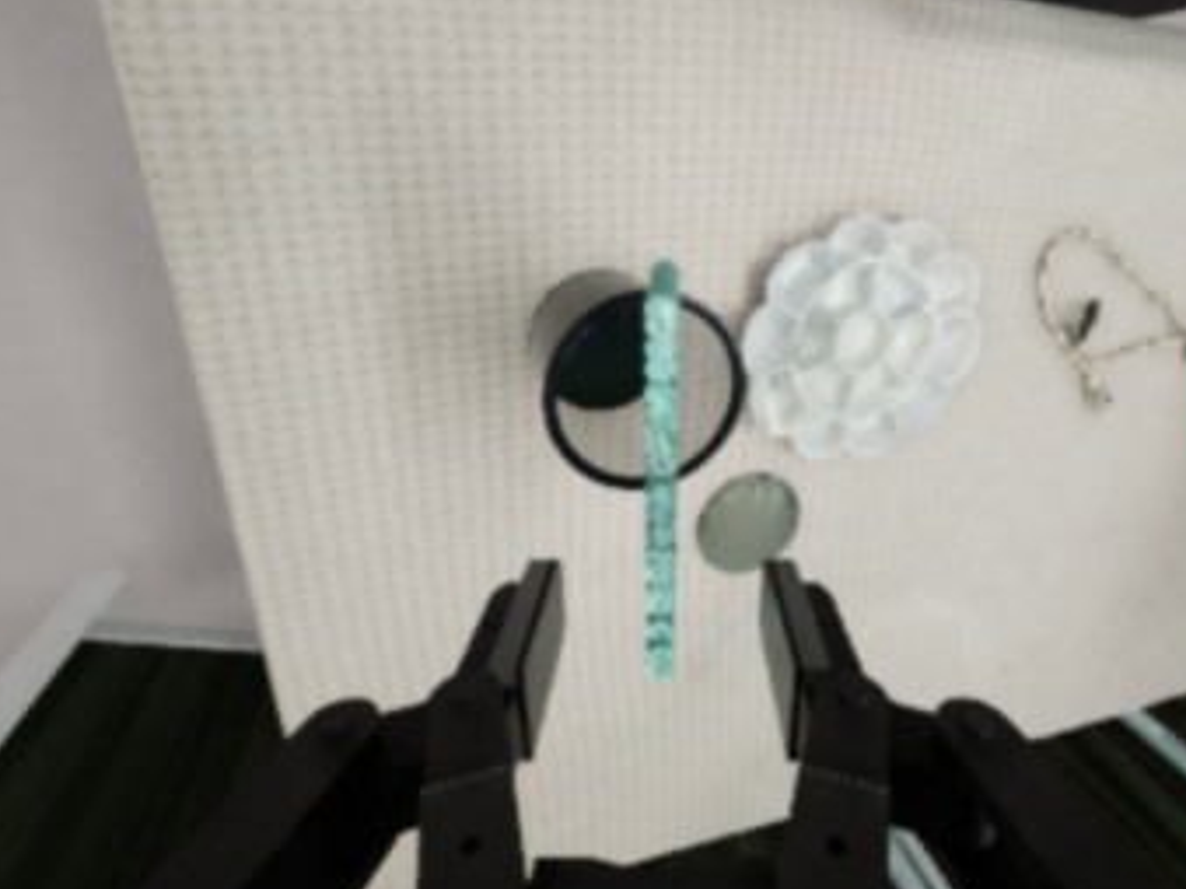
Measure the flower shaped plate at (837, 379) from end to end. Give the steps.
Real span ≈ 15.7 cm
Opposite edges: (794, 440), (931, 224)
Span in pixels = √((931 − 794)² + (440 − 224)²) = 256 px
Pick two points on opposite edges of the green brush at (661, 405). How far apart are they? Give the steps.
Real span ≈ 13.0 cm
Opposite edges: (658, 678), (663, 259)
Span in pixels = √((663 − 658)² + (678 − 259)²) = 419 px
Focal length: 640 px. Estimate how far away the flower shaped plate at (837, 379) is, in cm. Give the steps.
Distance from the camera = focal length × real span ÷ span in pixels = 640 × 15.7 ÷ 256 = 39.2 cm
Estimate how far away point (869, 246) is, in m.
0.389
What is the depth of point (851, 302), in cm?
39.9
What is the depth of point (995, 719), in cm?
10.1
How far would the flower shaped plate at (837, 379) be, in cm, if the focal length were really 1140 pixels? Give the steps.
Distance from the camera = focal length × real span ÷ span in pixels = 1140 × 15.7 ÷ 256 = 69.9 cm
